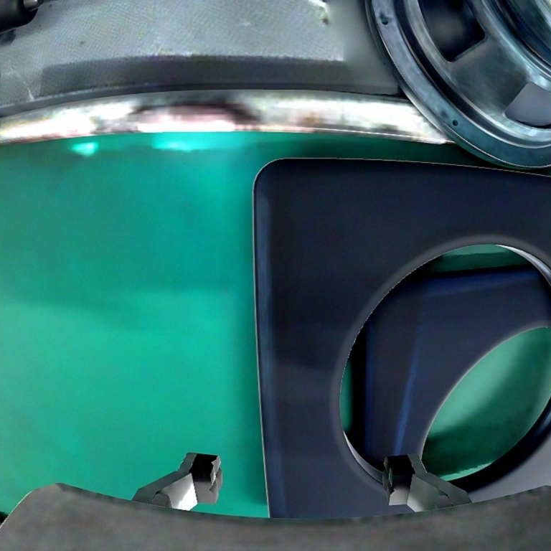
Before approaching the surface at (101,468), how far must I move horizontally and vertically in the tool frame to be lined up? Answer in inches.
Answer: Left 6.6 inches / down 3.2 inches
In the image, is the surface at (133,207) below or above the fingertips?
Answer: Above
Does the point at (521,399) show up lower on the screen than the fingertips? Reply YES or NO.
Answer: NO
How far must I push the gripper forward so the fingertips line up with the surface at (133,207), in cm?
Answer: About 7.0 centimetres
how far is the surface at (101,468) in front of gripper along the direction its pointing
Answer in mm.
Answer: About 75 millimetres
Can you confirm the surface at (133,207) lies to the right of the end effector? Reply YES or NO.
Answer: NO
